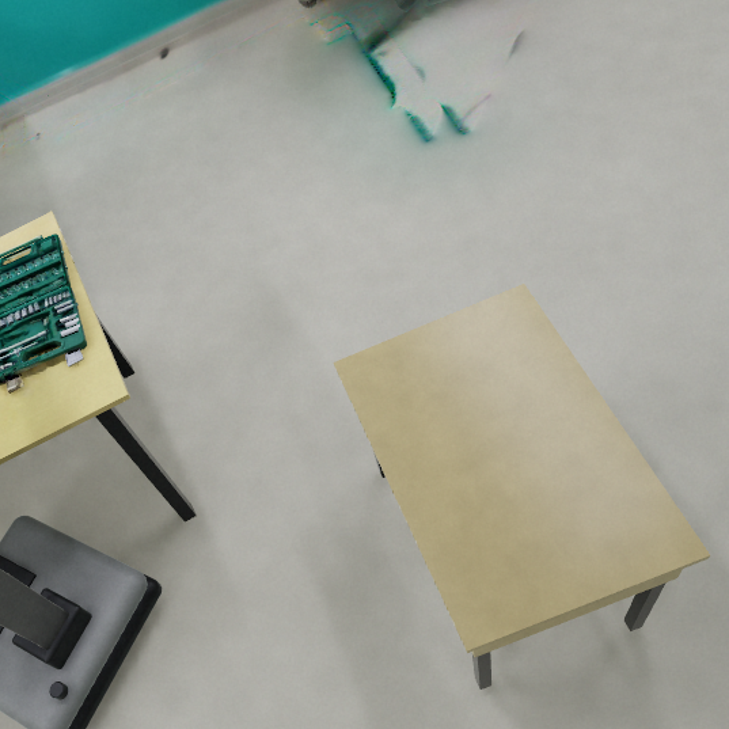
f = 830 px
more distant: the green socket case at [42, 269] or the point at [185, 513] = The point at [185, 513].
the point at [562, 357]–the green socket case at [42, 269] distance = 1.27 m.
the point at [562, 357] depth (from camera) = 1.89 m.
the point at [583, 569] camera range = 1.64 m.
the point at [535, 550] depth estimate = 1.67 m.
